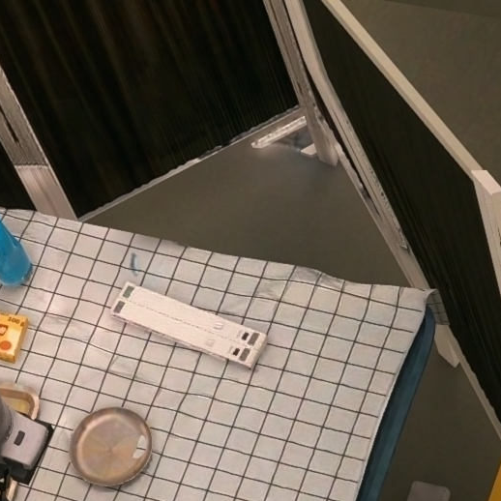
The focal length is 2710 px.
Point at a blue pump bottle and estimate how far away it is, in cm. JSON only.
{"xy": [0, 254], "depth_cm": 437.8}
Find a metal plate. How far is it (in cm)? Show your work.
Location: (105, 464)
Endpoints: (80, 476), (141, 415)
Size in the image = √((141 − 80)² + (476 − 415)²) = 86 px
Physical size ≈ 13.8 cm
Depth = focal length × physical size ÷ size in the image = 2710 × 13.8 ÷ 86 = 434.9 cm
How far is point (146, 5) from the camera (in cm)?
465.2
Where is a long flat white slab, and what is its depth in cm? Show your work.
Location: (192, 319)
Endpoints: (181, 344), (195, 307)
Size in the image = √((195 − 181)² + (344 − 307)²) = 40 px
Physical size ≈ 6.4 cm
Depth = focal length × physical size ÷ size in the image = 2710 × 6.4 ÷ 40 = 433.6 cm
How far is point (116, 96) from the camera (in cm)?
483.8
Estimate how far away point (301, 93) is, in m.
5.040
